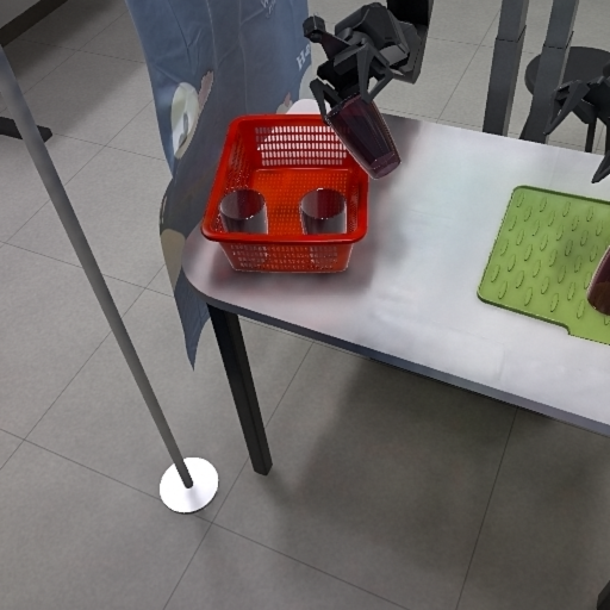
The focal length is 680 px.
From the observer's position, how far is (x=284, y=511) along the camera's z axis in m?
1.661

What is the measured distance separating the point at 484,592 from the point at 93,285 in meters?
1.077

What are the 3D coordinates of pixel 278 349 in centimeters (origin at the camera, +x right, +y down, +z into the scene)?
(-7.9, 13.2, 198.9)

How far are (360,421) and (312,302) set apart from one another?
0.774 meters

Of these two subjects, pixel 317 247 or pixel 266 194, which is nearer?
pixel 317 247

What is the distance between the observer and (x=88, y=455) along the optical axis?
1805 mm

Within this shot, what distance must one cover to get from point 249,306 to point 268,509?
742 millimetres

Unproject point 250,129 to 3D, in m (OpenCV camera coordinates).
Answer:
(-0.104, -0.338, 1.298)

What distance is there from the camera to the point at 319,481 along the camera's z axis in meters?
1.706

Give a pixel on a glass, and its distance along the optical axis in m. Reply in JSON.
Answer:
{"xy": [356, 123], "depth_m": 1.007}

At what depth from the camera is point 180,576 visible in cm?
157.7

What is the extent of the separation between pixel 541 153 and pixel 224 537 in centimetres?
112.5

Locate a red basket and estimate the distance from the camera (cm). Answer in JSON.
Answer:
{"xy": [290, 185], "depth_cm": 131.2}

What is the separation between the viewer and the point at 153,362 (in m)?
1.992

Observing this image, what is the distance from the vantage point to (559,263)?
3.706 ft

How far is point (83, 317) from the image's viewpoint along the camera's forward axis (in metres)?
2.130

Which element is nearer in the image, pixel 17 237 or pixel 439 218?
pixel 439 218

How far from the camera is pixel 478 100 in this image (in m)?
2.741

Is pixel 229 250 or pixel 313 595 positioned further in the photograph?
pixel 313 595
